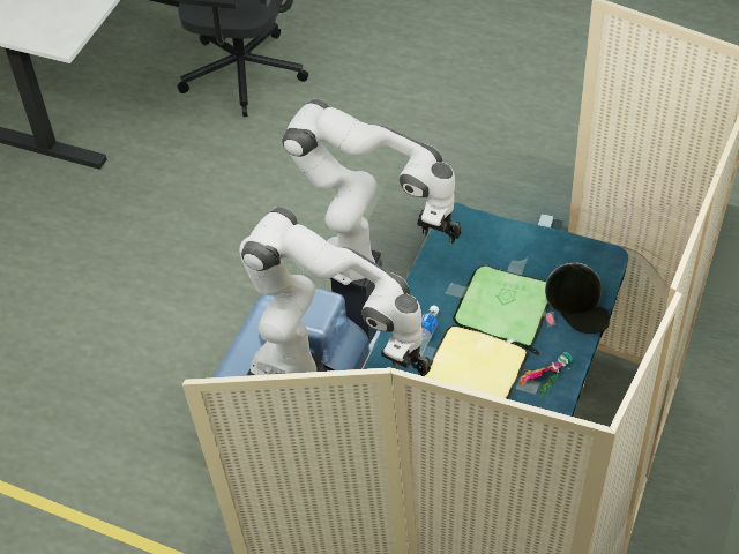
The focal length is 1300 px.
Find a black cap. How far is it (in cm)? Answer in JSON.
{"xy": [572, 289], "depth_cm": 443.2}
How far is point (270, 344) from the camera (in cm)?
434.4
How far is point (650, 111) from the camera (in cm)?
423.4
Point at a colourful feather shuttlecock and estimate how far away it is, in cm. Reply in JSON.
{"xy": [565, 359], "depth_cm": 434.4}
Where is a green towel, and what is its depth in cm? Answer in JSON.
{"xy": [522, 306], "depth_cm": 452.7}
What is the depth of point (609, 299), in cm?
454.0
